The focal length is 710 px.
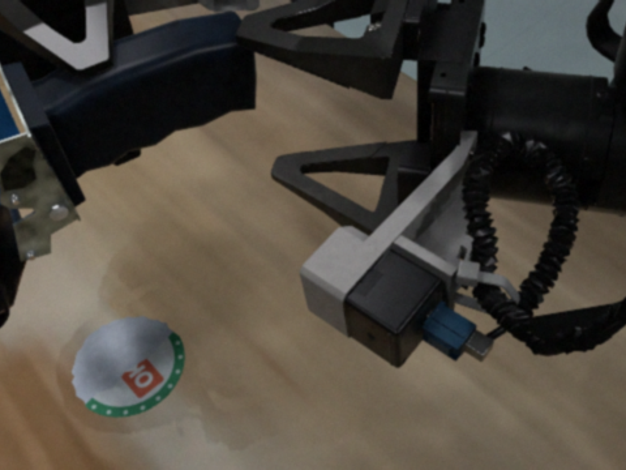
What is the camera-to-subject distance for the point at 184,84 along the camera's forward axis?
0.990 ft

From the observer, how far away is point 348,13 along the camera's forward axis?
299mm

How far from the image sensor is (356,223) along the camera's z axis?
35.0 centimetres

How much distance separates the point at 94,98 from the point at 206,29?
0.189ft

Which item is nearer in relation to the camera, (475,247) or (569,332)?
(569,332)

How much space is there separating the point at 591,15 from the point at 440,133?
73 millimetres

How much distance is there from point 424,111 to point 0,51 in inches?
8.03

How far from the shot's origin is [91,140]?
29.8 cm

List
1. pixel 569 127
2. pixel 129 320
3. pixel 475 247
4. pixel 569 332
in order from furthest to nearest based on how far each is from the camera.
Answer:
pixel 129 320
pixel 569 127
pixel 475 247
pixel 569 332

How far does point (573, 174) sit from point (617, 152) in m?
0.018

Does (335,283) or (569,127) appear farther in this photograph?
(569,127)

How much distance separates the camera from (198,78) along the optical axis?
30.4cm

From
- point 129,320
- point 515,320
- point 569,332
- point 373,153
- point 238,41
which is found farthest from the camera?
point 129,320

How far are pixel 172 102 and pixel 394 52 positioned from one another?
103 mm

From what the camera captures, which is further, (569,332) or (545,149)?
(545,149)

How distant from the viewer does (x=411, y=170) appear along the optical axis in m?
0.300

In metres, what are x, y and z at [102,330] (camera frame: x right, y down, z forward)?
(-0.140, 0.064, 0.469)

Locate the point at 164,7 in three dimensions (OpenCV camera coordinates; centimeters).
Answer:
(-8.0, -12.3, 38.1)

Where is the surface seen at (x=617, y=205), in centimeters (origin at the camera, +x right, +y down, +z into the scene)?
(12.4, -1.2, 28.8)

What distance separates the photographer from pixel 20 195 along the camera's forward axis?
11.13 inches

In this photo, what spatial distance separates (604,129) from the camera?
27.5 centimetres

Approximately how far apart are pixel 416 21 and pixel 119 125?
0.430 feet

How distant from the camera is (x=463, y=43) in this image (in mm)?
273
